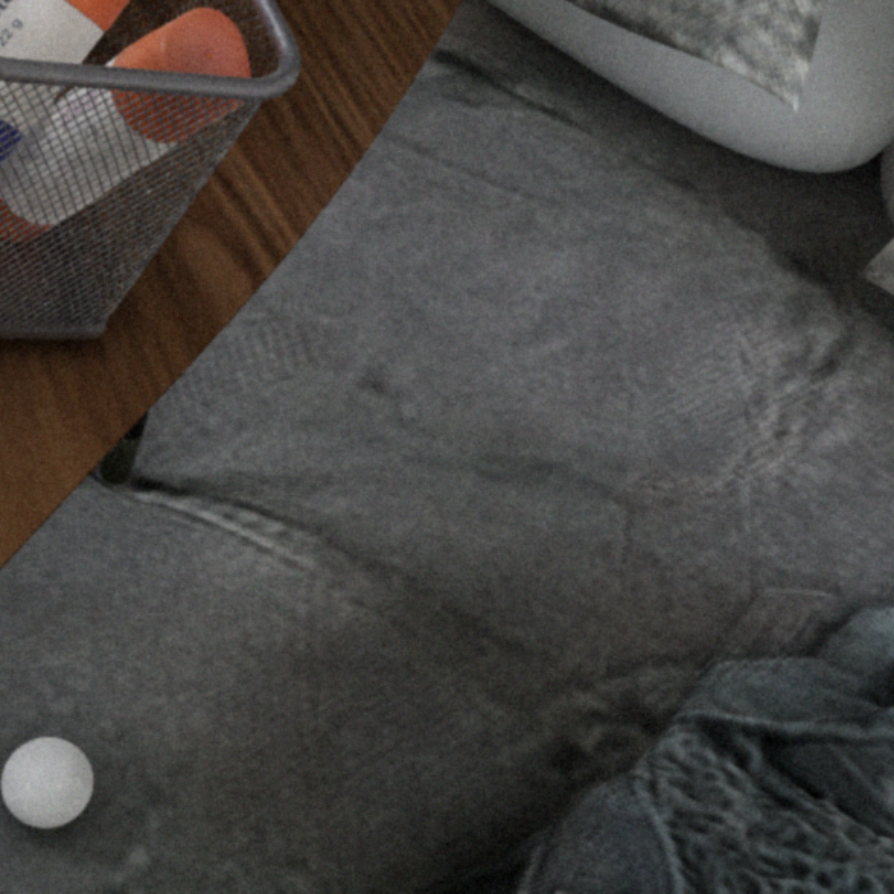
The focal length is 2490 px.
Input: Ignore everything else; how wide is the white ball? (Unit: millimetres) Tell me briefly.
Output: About 39 millimetres.
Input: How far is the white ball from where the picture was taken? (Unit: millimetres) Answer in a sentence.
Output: It's about 1085 millimetres away.
